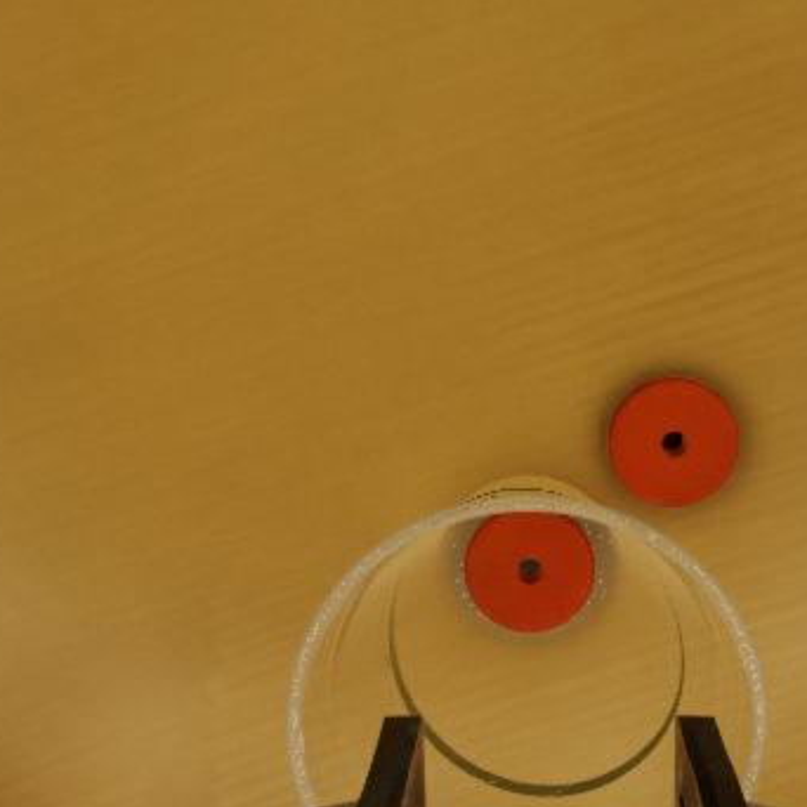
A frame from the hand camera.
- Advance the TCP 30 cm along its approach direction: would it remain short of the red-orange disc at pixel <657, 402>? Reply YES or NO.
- NO.
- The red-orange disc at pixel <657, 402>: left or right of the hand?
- Right, no doubt.
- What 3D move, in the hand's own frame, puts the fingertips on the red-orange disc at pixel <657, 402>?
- It's 3.2 cm right, 4.6 cm up and 11.6 cm forward.
